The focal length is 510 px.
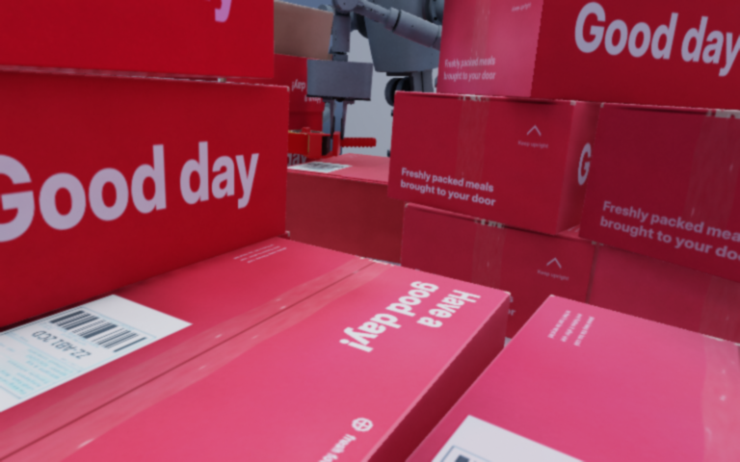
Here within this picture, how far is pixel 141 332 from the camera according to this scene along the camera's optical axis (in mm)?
394

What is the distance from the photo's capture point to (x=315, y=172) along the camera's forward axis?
3.858 ft

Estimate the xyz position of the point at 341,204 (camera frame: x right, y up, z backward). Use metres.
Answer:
(-0.064, 0.060, -1.164)

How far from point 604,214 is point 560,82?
0.618 feet

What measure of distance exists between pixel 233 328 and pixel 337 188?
2.529ft

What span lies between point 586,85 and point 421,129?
0.851 ft

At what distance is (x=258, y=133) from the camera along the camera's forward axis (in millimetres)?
586

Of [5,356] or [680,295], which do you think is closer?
[5,356]

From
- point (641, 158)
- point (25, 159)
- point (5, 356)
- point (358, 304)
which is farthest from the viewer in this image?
point (641, 158)

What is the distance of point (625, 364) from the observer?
37.5 centimetres

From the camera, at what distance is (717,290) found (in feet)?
2.08

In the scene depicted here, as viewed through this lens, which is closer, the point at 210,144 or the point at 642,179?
the point at 210,144

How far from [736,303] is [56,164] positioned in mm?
739

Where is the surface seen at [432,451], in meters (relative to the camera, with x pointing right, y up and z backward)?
(0.033, -0.117, -0.272)

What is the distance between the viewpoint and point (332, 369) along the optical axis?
358mm

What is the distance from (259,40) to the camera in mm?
540

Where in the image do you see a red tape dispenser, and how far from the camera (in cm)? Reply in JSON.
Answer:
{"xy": [313, 141], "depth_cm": 119.6}

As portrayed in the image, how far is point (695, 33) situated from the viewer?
2.404 feet
